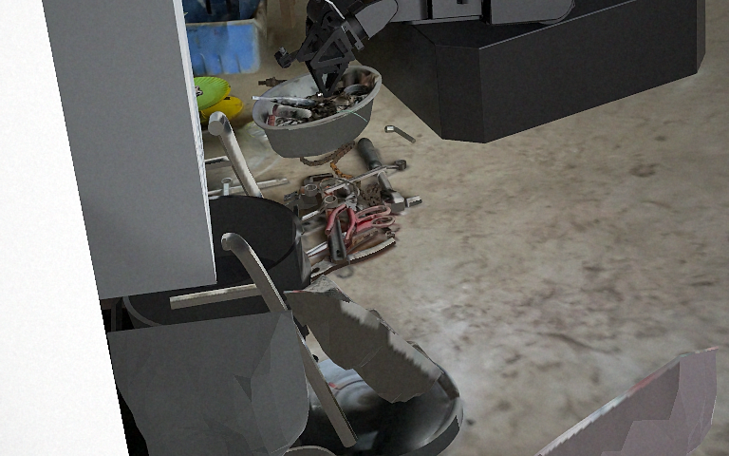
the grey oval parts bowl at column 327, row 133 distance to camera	423 cm
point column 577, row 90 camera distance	422 cm
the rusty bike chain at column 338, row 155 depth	425 cm
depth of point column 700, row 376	292 cm
